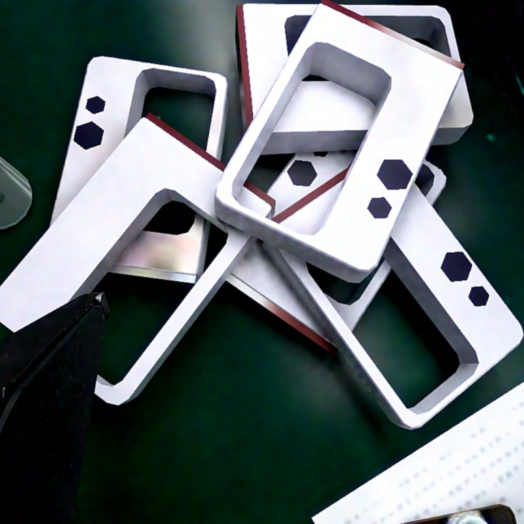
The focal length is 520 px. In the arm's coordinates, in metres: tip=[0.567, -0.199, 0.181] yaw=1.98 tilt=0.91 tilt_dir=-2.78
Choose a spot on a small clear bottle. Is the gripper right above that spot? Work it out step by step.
Small clear bottle: pixel (2, 192)
Spot straight below the gripper: (282, 333)
Gap right in the picture ≈ -0.119 m
Gap up in the picture ≈ 0.057 m
Picture right, in the arm's axes = (cos(yaw), sin(yaw)) = (cos(1.98), sin(1.98)) = (-0.398, 0.917)
Picture up, in the arm's axes = (-sin(yaw), cos(yaw)) = (-0.917, -0.398)
Move = gap right · picture right + gap up · picture up = -0.119 · (-0.398, 0.917) + 0.057 · (-0.917, -0.398) = (-0.005, -0.132) m
Target = tip + move = (0.567, -0.199) + (-0.005, -0.132) = (0.562, -0.331) m
Distance to move = √((-0.005)² + (-0.132)²) = 0.132 m
Lined up (within 0.02 m)? 0.132 ≥ 0.02, so no
